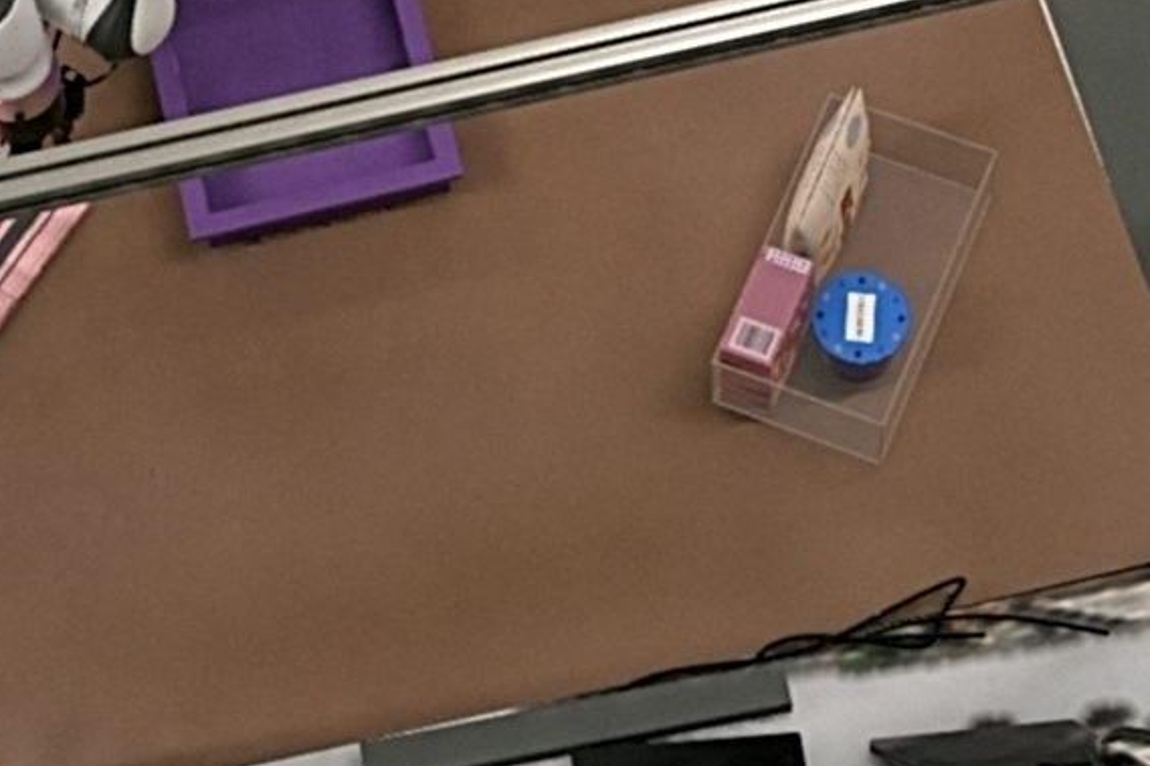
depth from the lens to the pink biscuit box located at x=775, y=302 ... 3.39m.
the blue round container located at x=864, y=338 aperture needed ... 0.09m.
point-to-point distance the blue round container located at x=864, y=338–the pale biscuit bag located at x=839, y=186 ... 0.15m.
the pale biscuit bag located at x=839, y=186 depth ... 3.45m.
